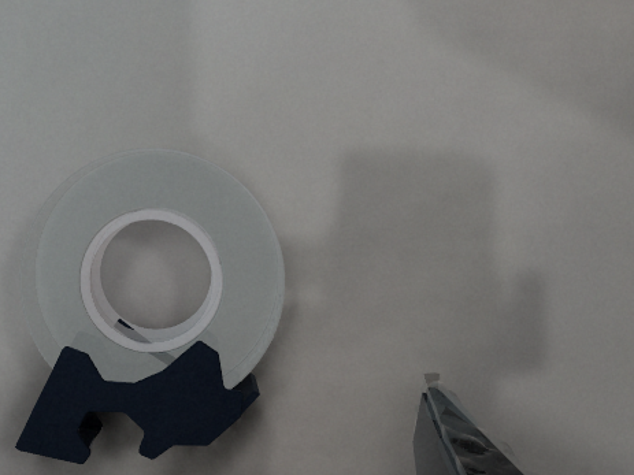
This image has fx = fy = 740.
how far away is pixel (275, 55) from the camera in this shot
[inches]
5.8 inches
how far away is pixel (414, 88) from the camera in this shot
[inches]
6.0 inches
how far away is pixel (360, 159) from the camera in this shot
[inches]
6.0 inches
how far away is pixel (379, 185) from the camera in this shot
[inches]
6.1 inches
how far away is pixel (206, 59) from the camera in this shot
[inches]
5.8 inches
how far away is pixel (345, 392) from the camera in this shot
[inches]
6.2 inches
